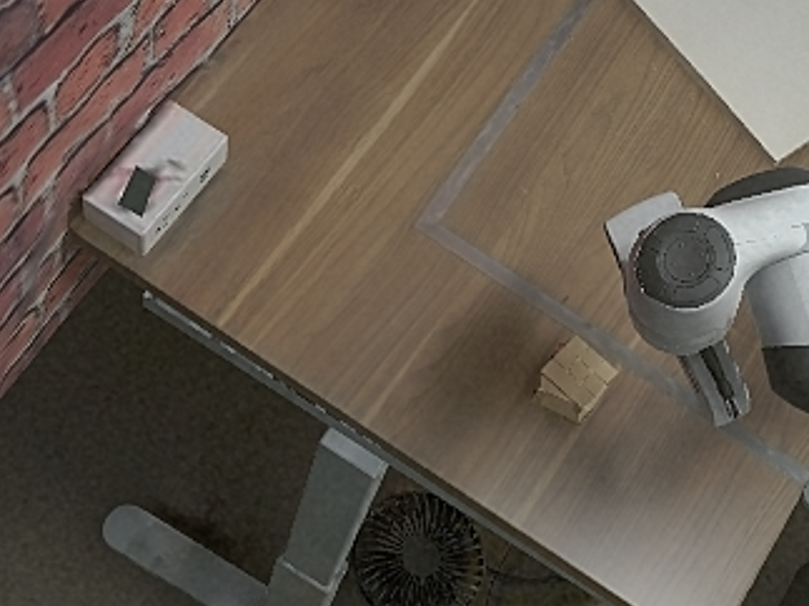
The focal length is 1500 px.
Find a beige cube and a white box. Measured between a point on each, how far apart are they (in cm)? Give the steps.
Beige cube: at (569, 399), depth ≈ 142.5 cm
White box: at (139, 206), depth ≈ 142.5 cm
Gap across the image ≈ 44.8 cm
Depth gap = 142.5 - 142.5 = 0.0 cm
Straight-line distance = √(gap across the image² + depth gap²) = √(44.8² + 0.0²) = 44.8 cm
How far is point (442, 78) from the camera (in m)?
1.594
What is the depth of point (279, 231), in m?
1.494
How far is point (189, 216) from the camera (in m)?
1.483
